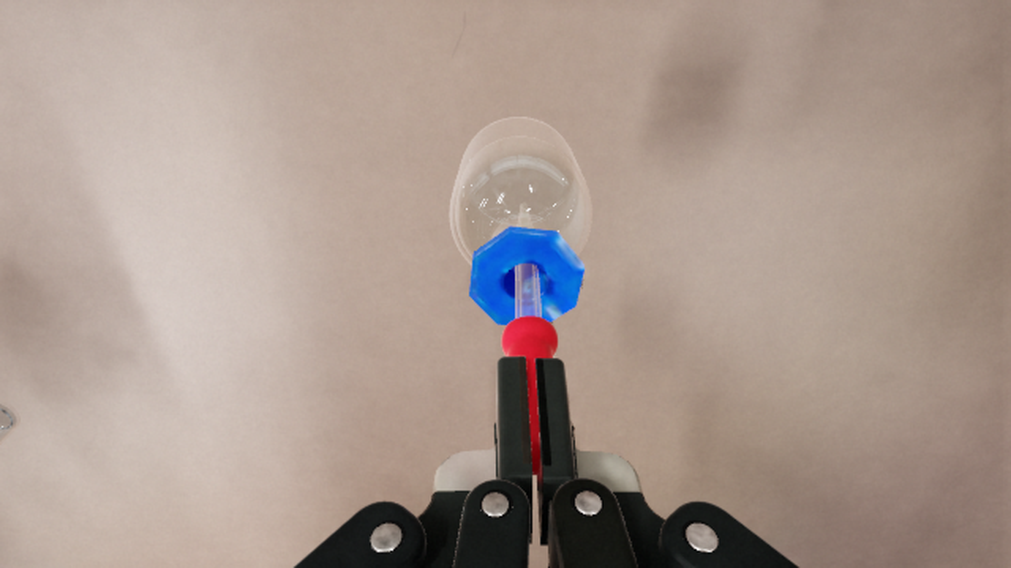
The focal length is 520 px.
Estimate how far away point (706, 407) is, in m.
0.343
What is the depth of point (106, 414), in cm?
34.4
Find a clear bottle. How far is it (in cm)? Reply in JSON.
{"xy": [542, 226], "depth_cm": 18.3}
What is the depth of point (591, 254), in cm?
28.1
